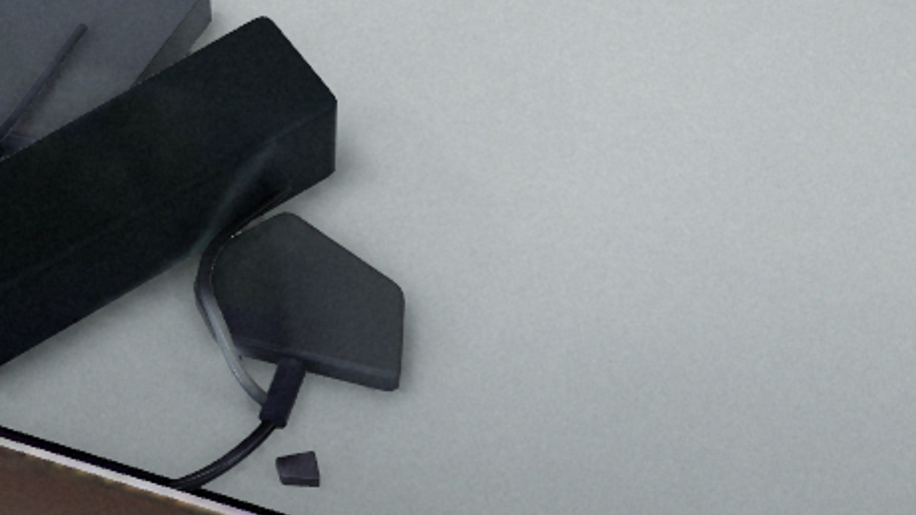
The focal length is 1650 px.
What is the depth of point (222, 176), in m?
0.760
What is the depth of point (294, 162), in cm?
79.3
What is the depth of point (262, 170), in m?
0.779
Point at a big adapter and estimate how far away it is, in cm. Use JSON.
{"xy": [64, 192], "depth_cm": 74.1}
